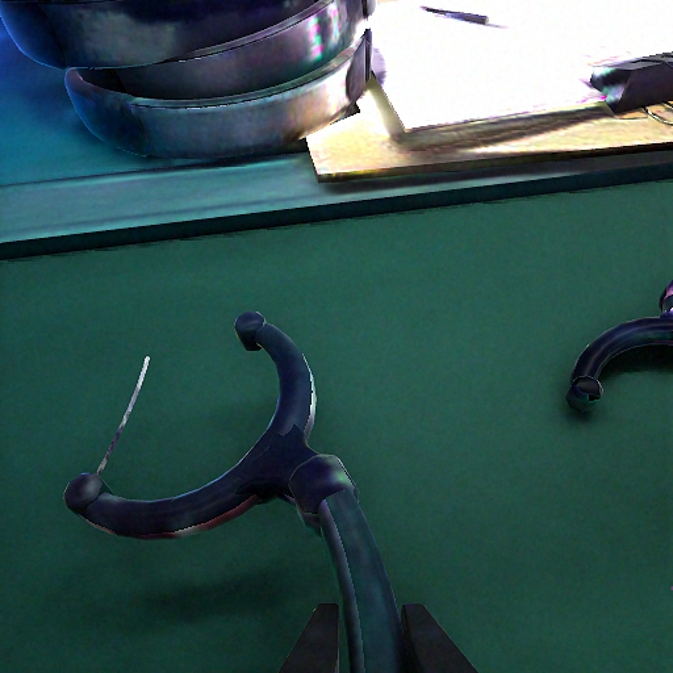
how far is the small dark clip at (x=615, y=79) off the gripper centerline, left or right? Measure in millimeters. Right: 138 millimeters.
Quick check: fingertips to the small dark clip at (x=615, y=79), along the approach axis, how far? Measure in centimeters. 20.7 centimeters.
